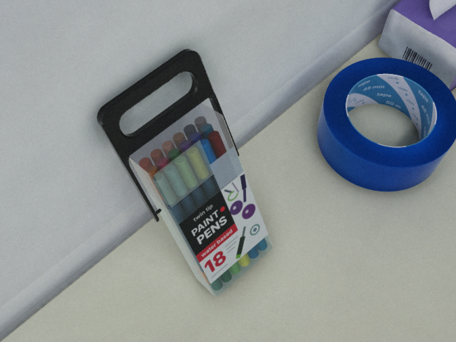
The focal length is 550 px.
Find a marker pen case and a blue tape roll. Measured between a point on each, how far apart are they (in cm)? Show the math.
Marker pen case: at (216, 257), depth ≈ 43.1 cm
Blue tape roll: at (431, 112), depth ≈ 49.6 cm
Difference in the image plane ≈ 23.1 cm
Depth difference = 49.6 - 43.1 = 6.5 cm
Total distance = sqrt(difference in the image plane^2 + depth difference^2) = sqrt(23.1^2 + 6.5^2) = 24.0 cm
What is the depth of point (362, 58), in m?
0.581
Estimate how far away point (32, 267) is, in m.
0.427
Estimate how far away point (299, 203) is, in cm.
50.3
